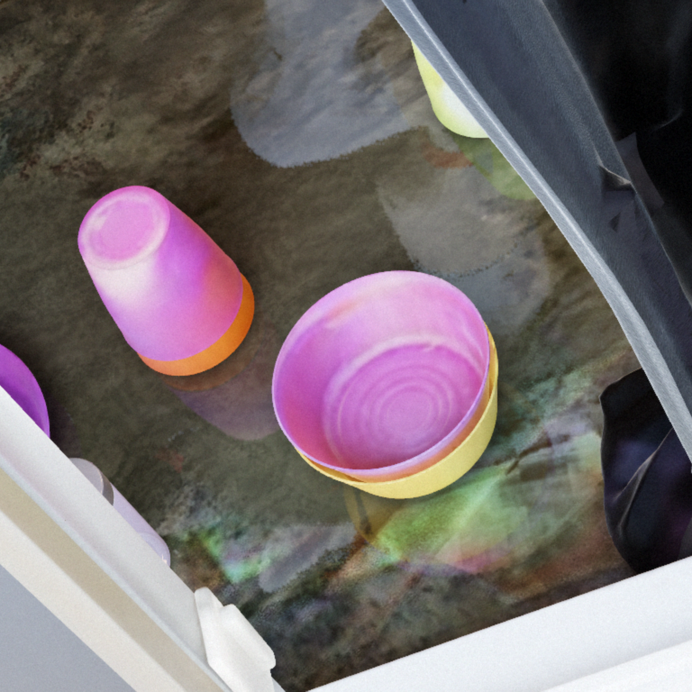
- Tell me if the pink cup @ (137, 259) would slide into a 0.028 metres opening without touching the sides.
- No.
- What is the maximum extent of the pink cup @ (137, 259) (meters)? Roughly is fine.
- 0.1 metres.
